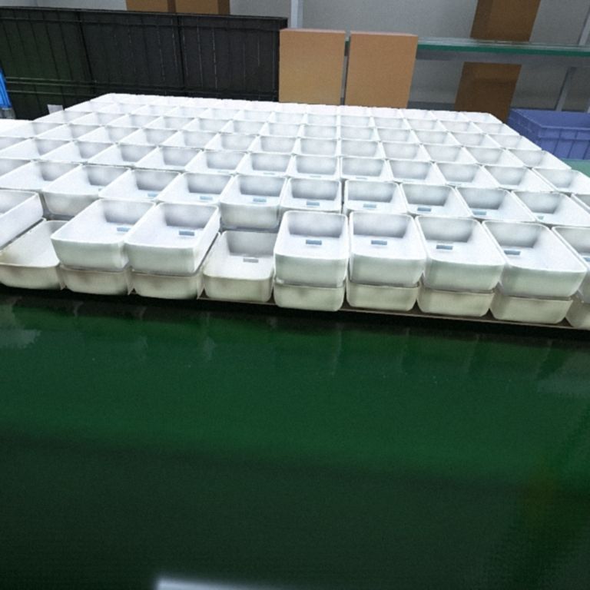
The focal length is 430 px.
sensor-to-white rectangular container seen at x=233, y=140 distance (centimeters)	42
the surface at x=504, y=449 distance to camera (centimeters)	17
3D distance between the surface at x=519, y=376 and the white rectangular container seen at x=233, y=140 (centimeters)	33
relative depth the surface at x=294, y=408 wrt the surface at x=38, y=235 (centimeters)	-9
